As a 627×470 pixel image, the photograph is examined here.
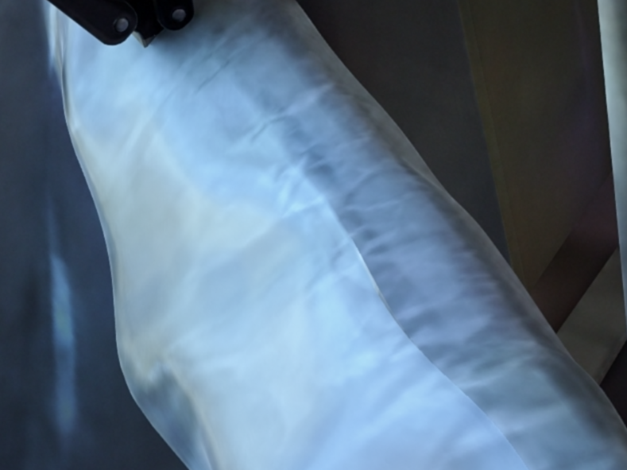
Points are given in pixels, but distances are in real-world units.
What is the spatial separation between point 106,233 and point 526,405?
20.9 cm

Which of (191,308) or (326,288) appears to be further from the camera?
(191,308)

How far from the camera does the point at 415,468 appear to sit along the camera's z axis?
0.67 metres

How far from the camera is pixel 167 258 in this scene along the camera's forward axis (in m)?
0.79

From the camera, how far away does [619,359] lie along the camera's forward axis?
1727mm

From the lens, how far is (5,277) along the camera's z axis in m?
0.89

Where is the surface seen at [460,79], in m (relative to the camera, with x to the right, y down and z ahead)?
(0.094, -0.099, 1.667)

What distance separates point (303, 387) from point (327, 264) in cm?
3.7

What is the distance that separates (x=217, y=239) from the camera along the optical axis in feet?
2.51

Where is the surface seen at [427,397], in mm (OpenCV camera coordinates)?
(30, 42, 675)

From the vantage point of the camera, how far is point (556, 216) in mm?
1801

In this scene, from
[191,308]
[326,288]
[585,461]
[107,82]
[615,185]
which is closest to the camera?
[585,461]

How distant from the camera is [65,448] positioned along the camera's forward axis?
36.35 inches

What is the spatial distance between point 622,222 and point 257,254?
0.60 metres

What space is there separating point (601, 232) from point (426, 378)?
1.16 m

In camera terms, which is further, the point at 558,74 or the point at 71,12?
the point at 558,74

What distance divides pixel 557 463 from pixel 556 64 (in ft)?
3.69

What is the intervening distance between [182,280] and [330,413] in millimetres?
99

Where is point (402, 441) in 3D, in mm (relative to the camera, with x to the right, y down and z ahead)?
(23, 54, 675)

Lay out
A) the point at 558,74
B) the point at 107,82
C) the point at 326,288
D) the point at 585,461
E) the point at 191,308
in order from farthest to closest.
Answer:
1. the point at 558,74
2. the point at 107,82
3. the point at 191,308
4. the point at 326,288
5. the point at 585,461

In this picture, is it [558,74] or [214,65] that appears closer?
[214,65]

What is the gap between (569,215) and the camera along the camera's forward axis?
181.9 cm

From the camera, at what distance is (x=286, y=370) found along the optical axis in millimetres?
717
